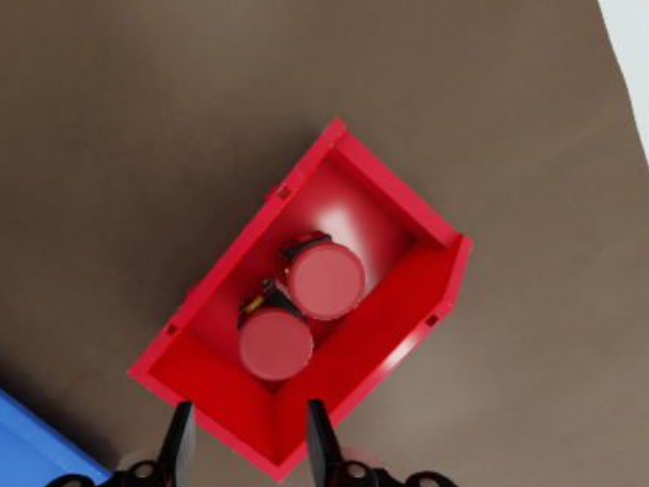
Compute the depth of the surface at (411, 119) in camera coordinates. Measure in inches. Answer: Approximately 10.5 in.
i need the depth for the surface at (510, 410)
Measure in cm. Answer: Estimated at 30.8 cm.
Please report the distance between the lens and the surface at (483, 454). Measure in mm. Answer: 310 mm, roughly.
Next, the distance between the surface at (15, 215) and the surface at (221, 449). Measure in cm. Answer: ~23.8 cm
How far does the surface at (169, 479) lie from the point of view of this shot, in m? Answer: It's roughly 0.094 m from the lens.
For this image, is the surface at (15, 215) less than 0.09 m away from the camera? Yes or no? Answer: no
